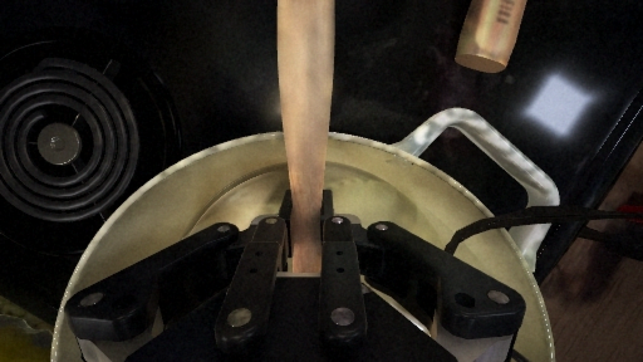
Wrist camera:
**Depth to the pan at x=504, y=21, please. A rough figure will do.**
19 cm.

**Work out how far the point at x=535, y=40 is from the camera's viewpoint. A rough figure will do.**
26 cm.

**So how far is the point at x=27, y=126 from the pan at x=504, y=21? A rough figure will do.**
37 cm.

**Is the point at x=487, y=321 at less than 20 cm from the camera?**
Yes.

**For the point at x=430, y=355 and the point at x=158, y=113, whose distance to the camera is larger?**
The point at x=158, y=113.

